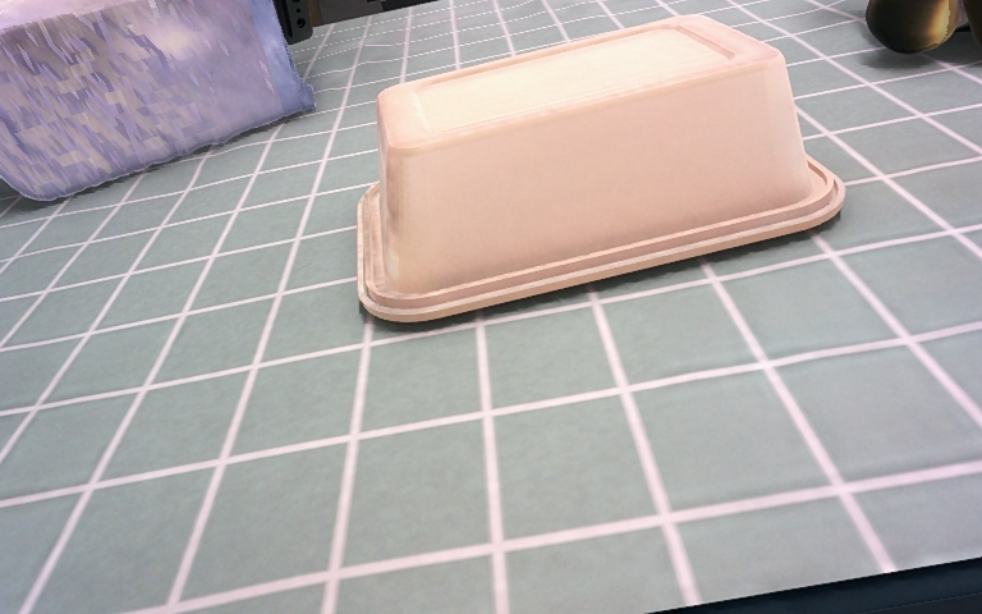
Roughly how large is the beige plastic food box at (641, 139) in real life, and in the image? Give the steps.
Real size ≈ 17.6 cm
Edge pixels: (364, 207), (793, 103)
Size in the image = √((793 − 364)² + (207 − 103)²) = 441 px
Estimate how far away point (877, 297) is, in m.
0.23
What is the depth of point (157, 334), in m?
0.30
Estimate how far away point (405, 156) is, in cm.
25.8
